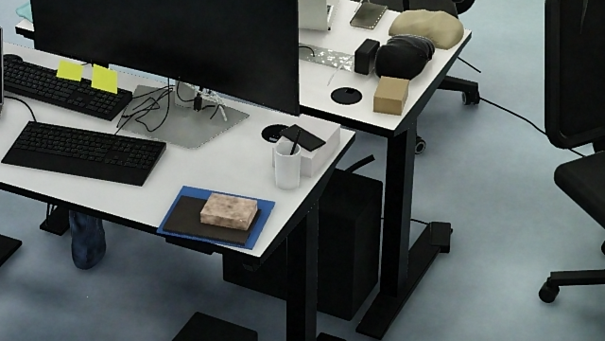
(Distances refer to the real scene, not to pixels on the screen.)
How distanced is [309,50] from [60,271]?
1.12 m

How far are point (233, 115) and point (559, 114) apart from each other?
99.5 centimetres

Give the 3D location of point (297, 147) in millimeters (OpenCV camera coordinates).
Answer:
(-13, -60, 4032)

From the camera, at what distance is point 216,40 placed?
4.08m

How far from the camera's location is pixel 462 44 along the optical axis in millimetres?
4692

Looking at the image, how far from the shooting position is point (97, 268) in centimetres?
503.1

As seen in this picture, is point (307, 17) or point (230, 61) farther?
point (307, 17)

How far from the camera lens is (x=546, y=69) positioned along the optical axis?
456.2cm

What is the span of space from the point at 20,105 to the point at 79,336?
2.617ft

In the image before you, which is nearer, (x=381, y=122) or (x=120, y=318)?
(x=381, y=122)

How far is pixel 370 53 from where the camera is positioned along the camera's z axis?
4.49 metres

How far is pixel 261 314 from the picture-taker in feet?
15.94

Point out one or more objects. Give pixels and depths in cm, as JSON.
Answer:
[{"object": "black bag", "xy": [391, 56], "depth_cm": 446.2}, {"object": "mottled brown block", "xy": [215, 210], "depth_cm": 390.2}, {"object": "blue folder", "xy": [202, 194], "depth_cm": 402.3}, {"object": "dark blue cloth", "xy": [86, 234], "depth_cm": 494.7}, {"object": "dark notebook", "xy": [186, 219], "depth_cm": 392.1}, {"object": "wide keyboard", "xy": [143, 158], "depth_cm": 413.5}]

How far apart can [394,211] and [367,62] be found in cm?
48.0

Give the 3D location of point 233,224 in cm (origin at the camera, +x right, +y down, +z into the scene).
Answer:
(-17.2, 13.3, 388.4)

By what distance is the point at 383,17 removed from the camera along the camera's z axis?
480.5 centimetres

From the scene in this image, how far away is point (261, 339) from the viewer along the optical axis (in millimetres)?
4763

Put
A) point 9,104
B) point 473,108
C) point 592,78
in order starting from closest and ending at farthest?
point 9,104, point 592,78, point 473,108
